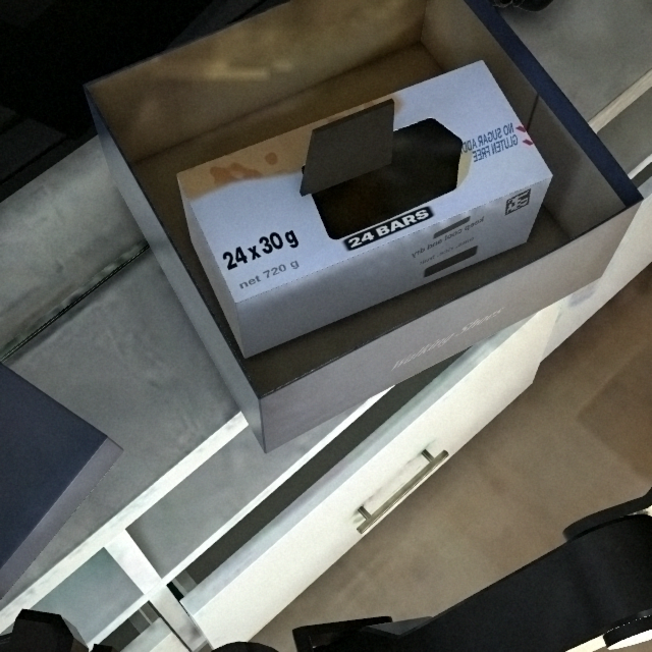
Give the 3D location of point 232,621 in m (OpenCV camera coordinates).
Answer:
(-0.096, 0.304, 1.062)

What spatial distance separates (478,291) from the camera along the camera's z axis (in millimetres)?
695

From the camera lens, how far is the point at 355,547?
1.35m

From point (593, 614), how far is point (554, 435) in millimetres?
1022

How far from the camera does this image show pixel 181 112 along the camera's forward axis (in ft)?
2.74

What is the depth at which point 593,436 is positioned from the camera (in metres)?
1.41

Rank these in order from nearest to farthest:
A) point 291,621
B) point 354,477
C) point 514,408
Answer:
1. point 354,477
2. point 291,621
3. point 514,408

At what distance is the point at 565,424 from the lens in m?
1.42

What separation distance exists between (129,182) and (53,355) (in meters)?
0.15

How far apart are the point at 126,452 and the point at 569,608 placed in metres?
0.42

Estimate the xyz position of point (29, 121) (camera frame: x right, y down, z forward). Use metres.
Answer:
(-0.227, -0.156, 0.790)

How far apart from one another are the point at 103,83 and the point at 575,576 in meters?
0.51

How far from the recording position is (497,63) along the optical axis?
0.82m

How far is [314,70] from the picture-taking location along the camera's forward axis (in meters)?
0.88

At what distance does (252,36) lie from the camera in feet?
2.63

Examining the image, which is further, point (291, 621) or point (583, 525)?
point (291, 621)

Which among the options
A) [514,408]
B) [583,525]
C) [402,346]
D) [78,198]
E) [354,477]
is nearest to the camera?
[583,525]

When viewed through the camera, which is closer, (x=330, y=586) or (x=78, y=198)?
(x=78, y=198)

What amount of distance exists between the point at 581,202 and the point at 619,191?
0.191 feet

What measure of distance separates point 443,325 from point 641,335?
835 mm

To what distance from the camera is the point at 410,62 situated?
91.5 cm

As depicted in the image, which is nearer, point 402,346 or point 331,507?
point 402,346

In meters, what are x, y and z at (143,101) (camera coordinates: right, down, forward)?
(-0.141, -0.174, 0.799)
